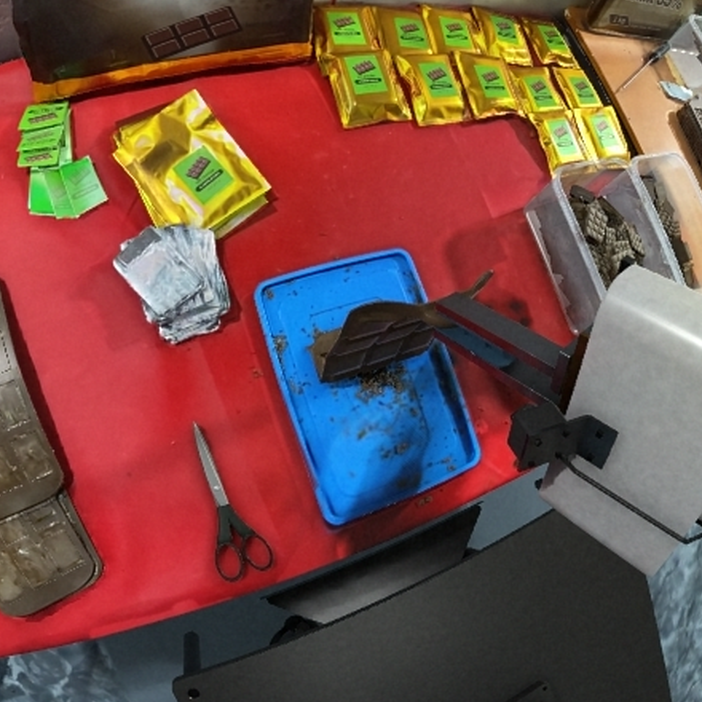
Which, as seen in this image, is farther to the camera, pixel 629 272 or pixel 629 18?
pixel 629 18

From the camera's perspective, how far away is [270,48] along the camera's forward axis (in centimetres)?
48.5

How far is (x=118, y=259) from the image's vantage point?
1.362 feet

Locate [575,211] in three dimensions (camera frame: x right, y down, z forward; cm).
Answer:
(24.8, -15.3, 53.5)

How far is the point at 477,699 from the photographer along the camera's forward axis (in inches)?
19.76

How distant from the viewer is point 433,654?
0.50 metres

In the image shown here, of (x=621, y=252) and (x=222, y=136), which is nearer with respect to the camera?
(x=222, y=136)

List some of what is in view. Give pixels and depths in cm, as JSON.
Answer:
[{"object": "large brown chocolate pack", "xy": [193, 19], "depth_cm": 42.5}, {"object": "brown chocolate mold", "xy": [367, 326], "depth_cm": 34.9}, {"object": "blue tray", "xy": [361, 442], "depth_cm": 47.9}, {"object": "gold pouch", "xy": [453, 24], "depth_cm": 58.9}, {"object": "fanned green labels", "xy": [48, 195], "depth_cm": 42.5}]

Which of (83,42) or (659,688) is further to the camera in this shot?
(659,688)

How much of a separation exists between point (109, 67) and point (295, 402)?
1.219 feet

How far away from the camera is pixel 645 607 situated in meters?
0.58

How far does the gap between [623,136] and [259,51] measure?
51.9 centimetres

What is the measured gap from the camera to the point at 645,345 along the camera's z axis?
198 mm

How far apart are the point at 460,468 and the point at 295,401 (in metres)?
0.17

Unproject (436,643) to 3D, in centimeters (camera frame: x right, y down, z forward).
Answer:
(8.5, 31.3, 50.1)

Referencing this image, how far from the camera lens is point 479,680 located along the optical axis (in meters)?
0.51

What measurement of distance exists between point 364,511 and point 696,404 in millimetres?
327

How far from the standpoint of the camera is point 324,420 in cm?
47.2
